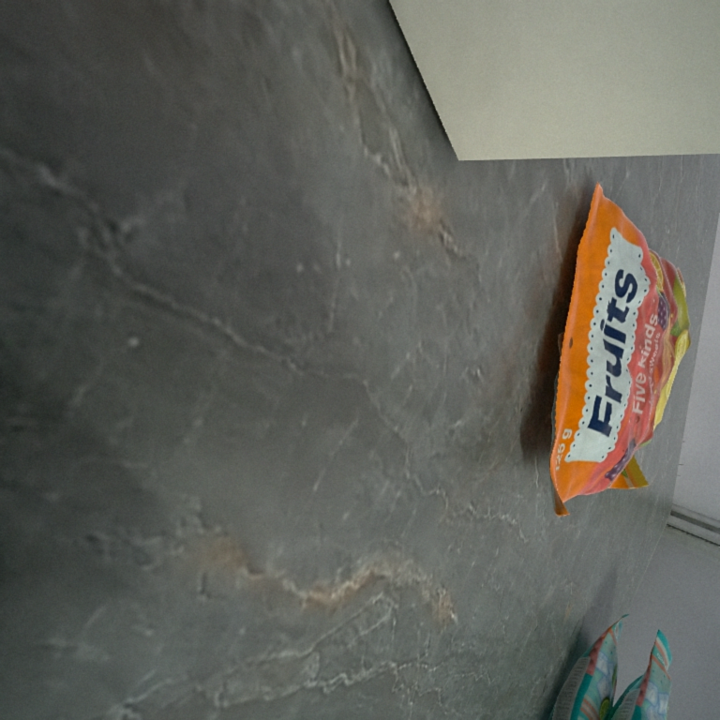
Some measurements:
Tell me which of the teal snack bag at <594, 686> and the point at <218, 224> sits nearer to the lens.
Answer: the point at <218, 224>
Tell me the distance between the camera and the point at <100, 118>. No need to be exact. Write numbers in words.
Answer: eight centimetres
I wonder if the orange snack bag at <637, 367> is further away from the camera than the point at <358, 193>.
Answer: yes
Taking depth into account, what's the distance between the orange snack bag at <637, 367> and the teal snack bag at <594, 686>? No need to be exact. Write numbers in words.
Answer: thirty-one centimetres
